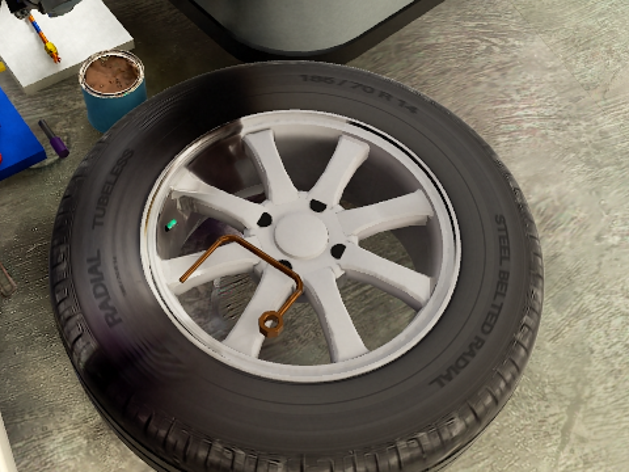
The punch at (62, 147) lies at roughly 1.25 meters from the camera.
Subtracting the depth of pixel (133, 361) from that of pixel (39, 47) gives 0.46 meters.
The depth of the rusty brown pipe at (278, 315) is 0.94 meters.
A string stretched from the rusty brown pipe at (278, 315) to the car wheel at (477, 323) would measure 0.23 meters.
Checking pixel (185, 265) against pixel (114, 53), the farther from the camera turns out to be pixel (114, 53).
The distance from the camera to the car wheel at (477, 323) is 0.95 meters.
